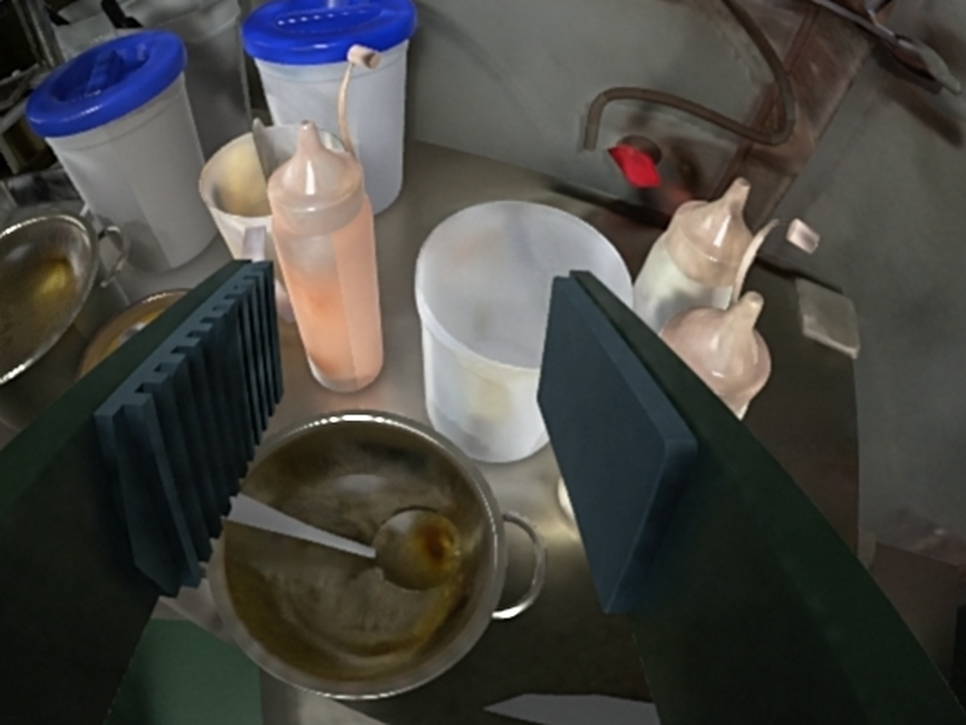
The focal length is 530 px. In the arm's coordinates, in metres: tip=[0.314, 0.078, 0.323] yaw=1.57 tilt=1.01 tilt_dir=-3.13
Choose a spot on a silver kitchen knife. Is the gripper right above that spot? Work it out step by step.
Silver kitchen knife: at (562, 709)
Going straight down, the gripper lands at: (413, 589)
Offset right in the picture ≈ 0.121 m
Offset up in the picture ≈ -0.101 m
Picture right, in the arm's axes = (cos(yaw), sin(yaw)) = (cos(1.57), sin(1.57)) = (0.001, 1.000)
Picture up, in the arm's axes = (-sin(yaw), cos(yaw)) = (-1.000, 0.001)
Move = offset right × picture right + offset up × picture up = 0.121 × (0.001, 1.000) + (-0.101) × (-1.000, 0.001) = (0.101, 0.121) m
New position = tip + move = (0.314, 0.078) + (0.101, 0.121) = (0.415, 0.199) m
Length of the move = √(0.101² + 0.121²) = 0.158 m
Lined up (within 0.02 m)? 0.158 ≥ 0.02, so no
